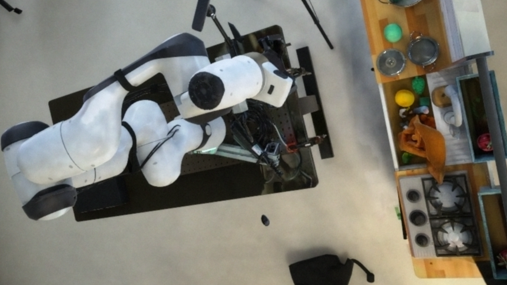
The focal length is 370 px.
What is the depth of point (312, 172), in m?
1.332
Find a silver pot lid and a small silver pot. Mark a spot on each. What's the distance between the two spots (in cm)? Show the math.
Silver pot lid: at (391, 62), depth ≈ 130.8 cm
Small silver pot: at (418, 48), depth ≈ 128.8 cm
Difference across the image ≈ 9.8 cm
Depth difference = 130.8 - 128.8 = 2.0 cm
Distance = √(difference across the image² + depth difference²) = √(9.8² + 2.0²) = 10.0 cm
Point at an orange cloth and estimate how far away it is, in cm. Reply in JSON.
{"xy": [431, 150], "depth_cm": 125.1}
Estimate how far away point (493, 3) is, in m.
1.681
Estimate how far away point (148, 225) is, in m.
2.518
